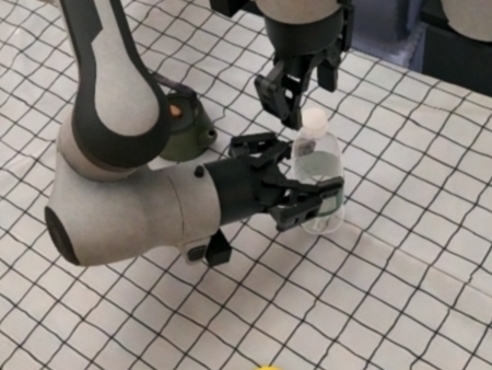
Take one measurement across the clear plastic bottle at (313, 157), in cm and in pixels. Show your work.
Physical size ≈ 6.0 cm
Edge pixels: (290, 160), (342, 154)
Size in pixels = √((342 − 290)² + (160 − 154)²) = 52 px
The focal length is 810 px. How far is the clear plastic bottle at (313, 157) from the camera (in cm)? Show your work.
Depth = focal length × physical size ÷ size in pixels = 810 × 6.0 ÷ 52 = 93.5 cm
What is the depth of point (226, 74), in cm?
124.1
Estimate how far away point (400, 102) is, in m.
1.162
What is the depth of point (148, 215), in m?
0.856
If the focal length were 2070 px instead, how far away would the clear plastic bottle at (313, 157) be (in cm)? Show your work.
Depth = focal length × physical size ÷ size in pixels = 2070 × 6.0 ÷ 52 = 238.8 cm
